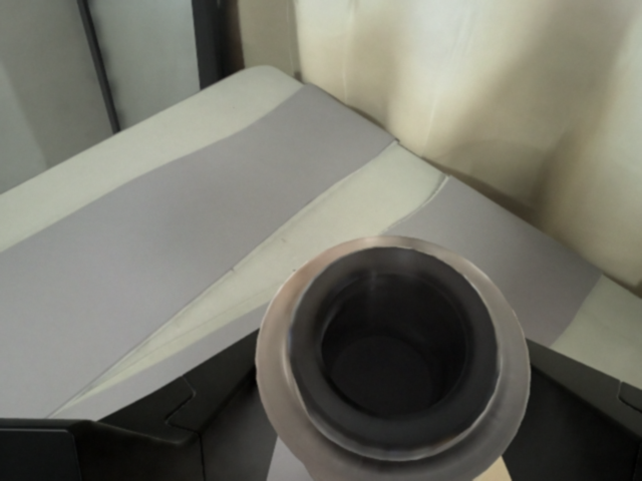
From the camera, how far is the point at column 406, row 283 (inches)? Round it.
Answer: 3
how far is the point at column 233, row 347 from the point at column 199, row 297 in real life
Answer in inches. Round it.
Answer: 16
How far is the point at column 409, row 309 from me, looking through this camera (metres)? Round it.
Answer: 0.08
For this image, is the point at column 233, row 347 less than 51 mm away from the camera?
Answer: No
